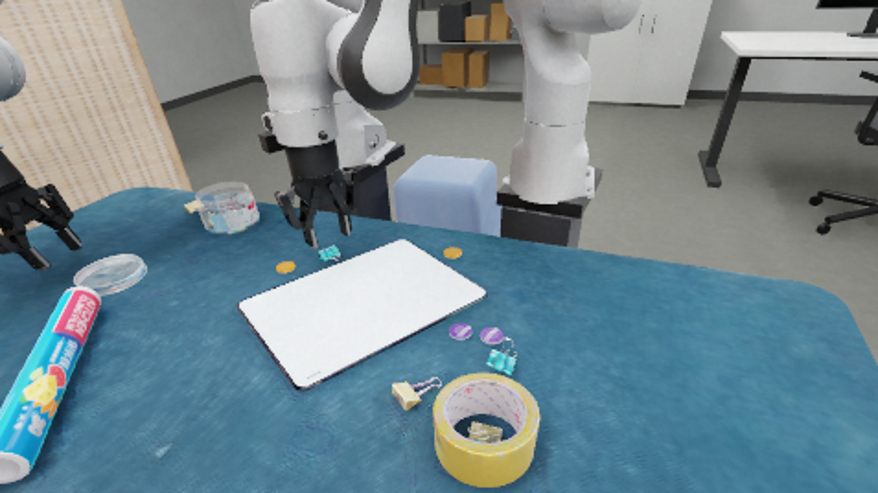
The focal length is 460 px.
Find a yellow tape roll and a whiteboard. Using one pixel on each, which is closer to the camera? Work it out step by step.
Yellow tape roll: at (508, 462), depth ≈ 40.8 cm
Whiteboard: at (299, 321), depth ≈ 63.4 cm
Depths: 40.8 < 63.4
Closer to the camera: yellow tape roll
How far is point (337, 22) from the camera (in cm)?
58.8
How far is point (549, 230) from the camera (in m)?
0.90
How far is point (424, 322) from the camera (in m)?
0.62
